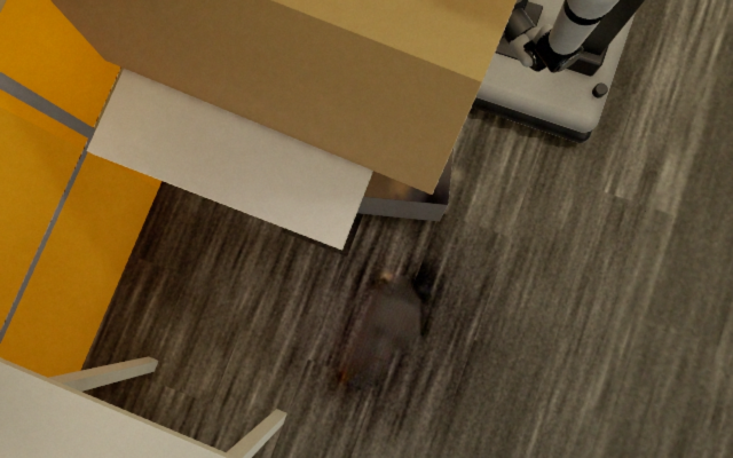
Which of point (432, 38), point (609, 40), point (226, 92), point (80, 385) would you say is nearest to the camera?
point (432, 38)

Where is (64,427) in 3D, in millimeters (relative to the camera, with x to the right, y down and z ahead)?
(-620, 408, 1118)

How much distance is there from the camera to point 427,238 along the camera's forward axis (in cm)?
188.1

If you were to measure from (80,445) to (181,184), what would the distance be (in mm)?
573

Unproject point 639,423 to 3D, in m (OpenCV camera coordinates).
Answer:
(0.884, 0.628, 1.761)

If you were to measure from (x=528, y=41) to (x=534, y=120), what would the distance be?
2.762 feet

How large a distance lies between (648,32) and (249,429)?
1.965m

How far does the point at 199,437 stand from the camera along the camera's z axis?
1.829 m

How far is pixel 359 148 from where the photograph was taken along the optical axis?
3.496 ft

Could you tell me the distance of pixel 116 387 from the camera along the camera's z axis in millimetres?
1867

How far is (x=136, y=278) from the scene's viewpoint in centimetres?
191.6

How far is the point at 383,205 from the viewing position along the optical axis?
1.697m

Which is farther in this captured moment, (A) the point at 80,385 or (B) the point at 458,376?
(B) the point at 458,376

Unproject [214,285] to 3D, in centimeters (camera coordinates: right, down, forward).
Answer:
(-52.9, 19.8, 189.8)

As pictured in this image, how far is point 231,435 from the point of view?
1824 millimetres

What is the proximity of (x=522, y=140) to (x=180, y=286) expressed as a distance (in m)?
1.305

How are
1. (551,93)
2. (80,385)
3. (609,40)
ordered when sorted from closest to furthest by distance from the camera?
(80,385) → (609,40) → (551,93)

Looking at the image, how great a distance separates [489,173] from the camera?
190.1 cm

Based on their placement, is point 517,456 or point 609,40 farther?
point 517,456

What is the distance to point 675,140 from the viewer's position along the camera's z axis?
1882 millimetres

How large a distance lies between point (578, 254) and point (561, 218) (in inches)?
5.36

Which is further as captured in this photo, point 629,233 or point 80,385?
point 629,233

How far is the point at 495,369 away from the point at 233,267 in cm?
95.9
